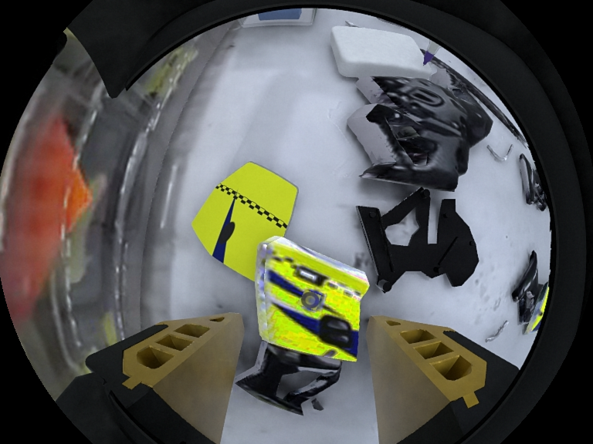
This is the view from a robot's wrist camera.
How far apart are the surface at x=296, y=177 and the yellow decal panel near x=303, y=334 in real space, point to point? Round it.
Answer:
7 centimetres
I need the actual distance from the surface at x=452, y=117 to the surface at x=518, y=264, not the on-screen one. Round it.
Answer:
12 centimetres
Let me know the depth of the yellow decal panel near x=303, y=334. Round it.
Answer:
8 centimetres
